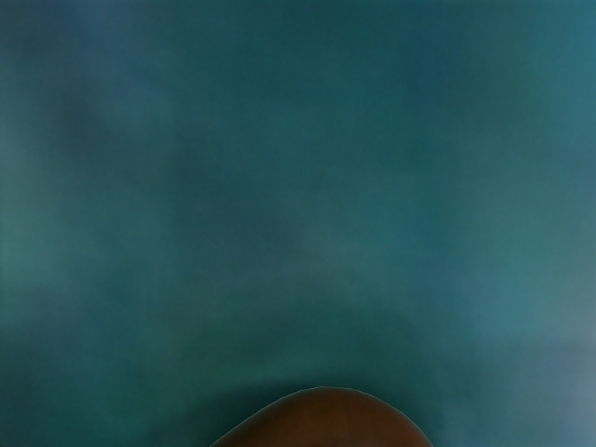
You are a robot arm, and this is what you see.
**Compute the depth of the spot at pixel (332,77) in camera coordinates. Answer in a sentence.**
The spot at pixel (332,77) is at a depth of 0.077 m.

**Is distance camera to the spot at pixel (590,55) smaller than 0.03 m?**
no

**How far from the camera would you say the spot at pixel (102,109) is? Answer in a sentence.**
Seen from the camera, the spot at pixel (102,109) lies at a depth of 0.079 m.

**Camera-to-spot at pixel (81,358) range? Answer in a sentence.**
The camera is separated from the spot at pixel (81,358) by 0.098 m.

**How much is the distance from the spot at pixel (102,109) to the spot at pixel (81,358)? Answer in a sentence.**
The Euclidean distance from the spot at pixel (102,109) to the spot at pixel (81,358) measures 0.037 m.

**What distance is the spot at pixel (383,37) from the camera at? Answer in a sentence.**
The distance between the lens and the spot at pixel (383,37) is 0.074 m.

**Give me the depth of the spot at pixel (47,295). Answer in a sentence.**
The depth of the spot at pixel (47,295) is 0.092 m.

